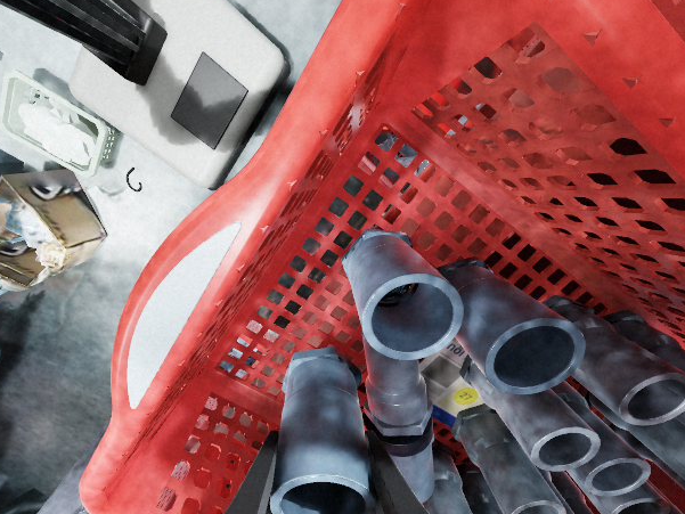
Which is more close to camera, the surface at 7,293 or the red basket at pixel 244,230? red basket at pixel 244,230
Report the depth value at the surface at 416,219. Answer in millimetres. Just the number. 143
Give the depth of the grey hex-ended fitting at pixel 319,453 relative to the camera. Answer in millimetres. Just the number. 82
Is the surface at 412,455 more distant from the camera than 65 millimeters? yes
